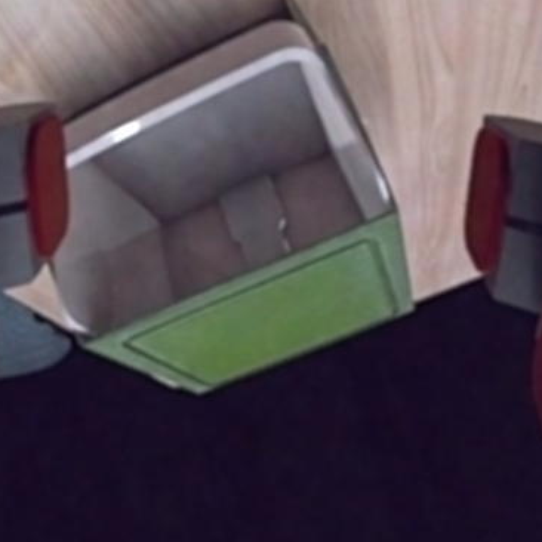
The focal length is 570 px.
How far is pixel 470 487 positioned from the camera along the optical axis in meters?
1.350

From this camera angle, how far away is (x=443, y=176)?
45.7cm

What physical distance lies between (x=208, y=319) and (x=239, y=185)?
143 mm

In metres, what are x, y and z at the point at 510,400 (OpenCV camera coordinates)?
(0.659, 0.350, 1.453)

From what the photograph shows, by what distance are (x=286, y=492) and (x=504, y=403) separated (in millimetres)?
638

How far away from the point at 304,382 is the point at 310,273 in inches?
52.60

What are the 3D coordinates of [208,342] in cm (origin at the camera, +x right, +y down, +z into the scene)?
(-3.0, 3.4, 26.9)

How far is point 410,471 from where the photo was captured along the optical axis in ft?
4.652

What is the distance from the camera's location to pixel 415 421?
149.8cm

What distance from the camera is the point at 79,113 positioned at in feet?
0.917

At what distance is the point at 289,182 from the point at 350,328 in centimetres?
10.4

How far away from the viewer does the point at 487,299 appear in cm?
154.6

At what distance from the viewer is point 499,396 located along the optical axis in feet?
4.805

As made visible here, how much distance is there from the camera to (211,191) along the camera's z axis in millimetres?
362

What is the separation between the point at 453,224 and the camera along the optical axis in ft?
1.786

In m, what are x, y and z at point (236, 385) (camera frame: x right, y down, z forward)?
(-0.097, 0.322, 1.582)
